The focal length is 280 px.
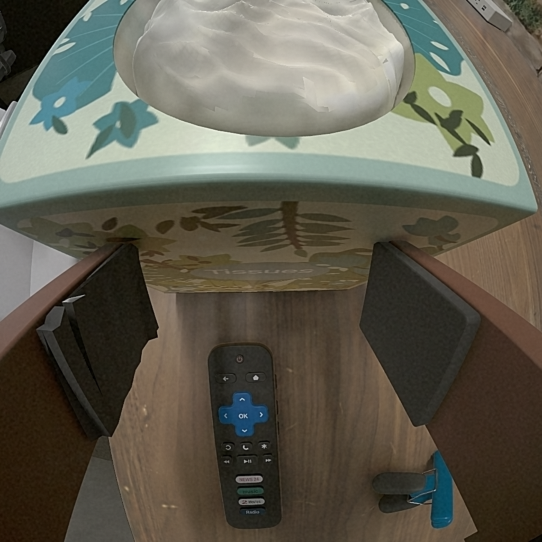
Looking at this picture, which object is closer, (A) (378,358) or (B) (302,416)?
(A) (378,358)

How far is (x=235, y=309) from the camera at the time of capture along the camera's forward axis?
0.179 meters

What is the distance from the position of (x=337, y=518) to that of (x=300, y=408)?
0.111 metres

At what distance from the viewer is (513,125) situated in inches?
9.47

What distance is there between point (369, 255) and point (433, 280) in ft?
0.111

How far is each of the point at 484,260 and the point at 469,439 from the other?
0.773ft

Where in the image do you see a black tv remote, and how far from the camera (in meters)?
(230,373), 0.152 meters

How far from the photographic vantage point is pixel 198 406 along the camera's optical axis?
6.52 inches

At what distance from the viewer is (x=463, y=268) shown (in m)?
0.195

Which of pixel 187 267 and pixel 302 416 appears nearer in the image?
pixel 187 267

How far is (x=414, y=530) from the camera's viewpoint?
151 millimetres

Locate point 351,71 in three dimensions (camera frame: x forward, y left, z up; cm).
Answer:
(3.5, -1.3, 3.2)

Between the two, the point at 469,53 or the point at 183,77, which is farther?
the point at 469,53

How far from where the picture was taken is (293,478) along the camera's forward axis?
0.159 metres

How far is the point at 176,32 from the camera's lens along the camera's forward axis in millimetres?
39

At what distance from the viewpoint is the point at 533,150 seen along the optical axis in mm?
237

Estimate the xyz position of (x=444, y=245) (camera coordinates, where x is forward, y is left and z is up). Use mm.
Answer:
(65, -47, 7)

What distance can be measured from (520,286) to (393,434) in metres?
0.191
